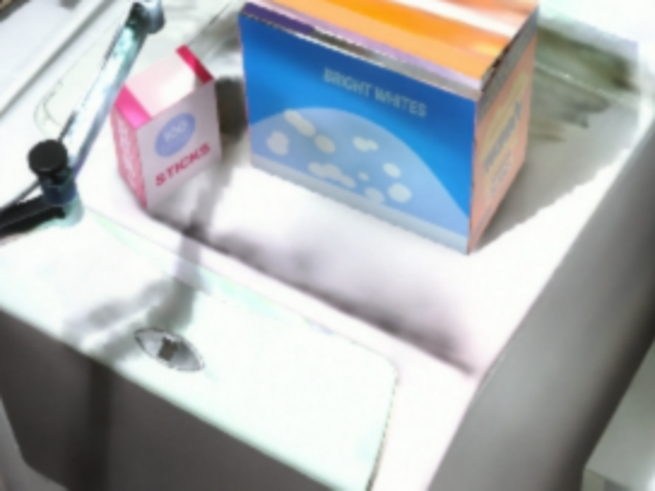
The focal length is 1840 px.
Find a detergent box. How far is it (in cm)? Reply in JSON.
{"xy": [444, 80], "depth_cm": 203.2}
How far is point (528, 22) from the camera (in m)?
1.923
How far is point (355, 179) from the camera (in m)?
2.042
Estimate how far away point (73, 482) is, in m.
2.372
